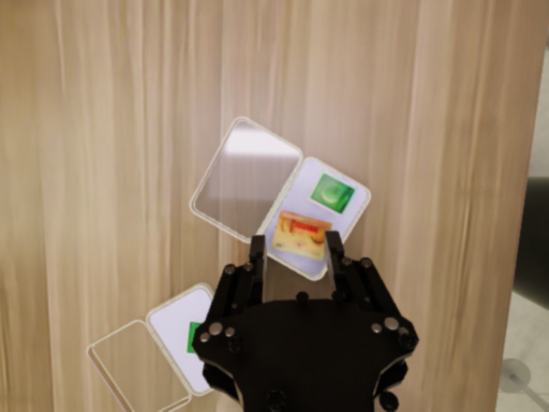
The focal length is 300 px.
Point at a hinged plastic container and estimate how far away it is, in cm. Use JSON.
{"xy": [247, 155], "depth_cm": 22.4}
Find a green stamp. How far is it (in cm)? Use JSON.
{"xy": [337, 194], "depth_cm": 21.8}
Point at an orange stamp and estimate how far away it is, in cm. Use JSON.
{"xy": [292, 240], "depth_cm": 22.2}
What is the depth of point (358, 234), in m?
0.23
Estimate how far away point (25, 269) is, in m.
0.24
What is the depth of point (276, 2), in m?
0.21
